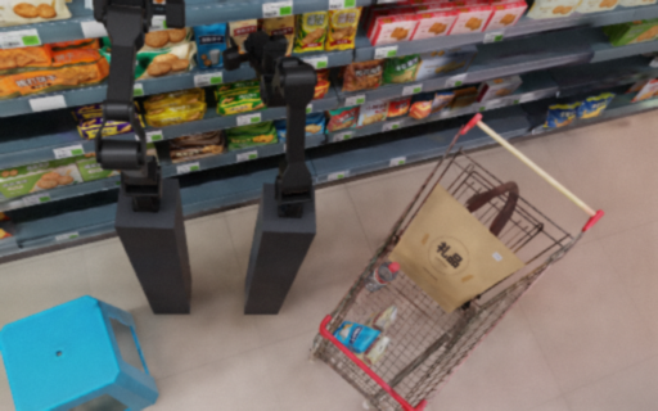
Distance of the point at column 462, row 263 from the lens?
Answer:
1.73 meters
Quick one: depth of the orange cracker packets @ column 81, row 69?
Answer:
1.34 meters
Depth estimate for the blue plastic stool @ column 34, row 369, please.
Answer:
1.50 meters
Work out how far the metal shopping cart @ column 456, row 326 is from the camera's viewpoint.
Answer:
1.88 meters
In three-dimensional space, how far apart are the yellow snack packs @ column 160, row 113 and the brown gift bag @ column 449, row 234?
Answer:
1.01 meters
